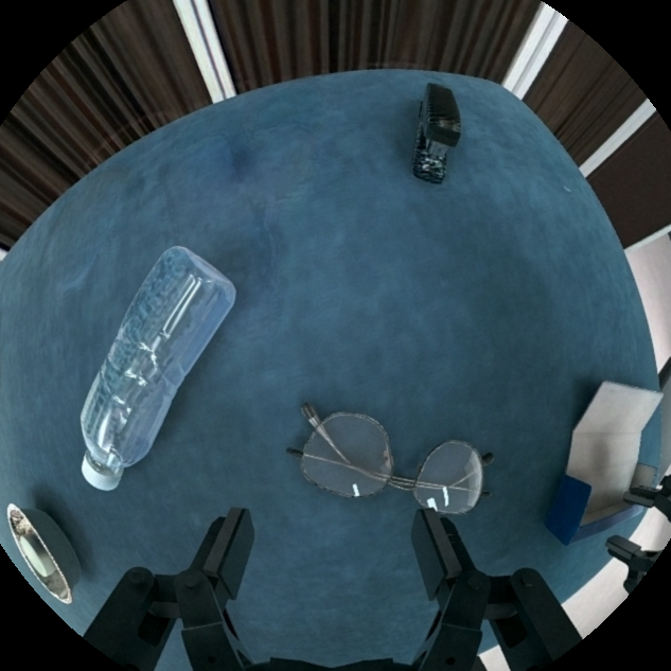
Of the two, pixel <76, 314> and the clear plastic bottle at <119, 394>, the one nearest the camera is the clear plastic bottle at <119, 394>.
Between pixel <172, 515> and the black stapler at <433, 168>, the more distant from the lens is the black stapler at <433, 168>.
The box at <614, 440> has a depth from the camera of 15.2 cm.
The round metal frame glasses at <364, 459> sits 14.1 cm from the camera.
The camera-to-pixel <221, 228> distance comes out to 18.2 cm.
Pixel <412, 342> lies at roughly 16.9 cm from the camera.
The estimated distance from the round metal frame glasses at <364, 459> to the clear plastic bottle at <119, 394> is 14.3 cm.
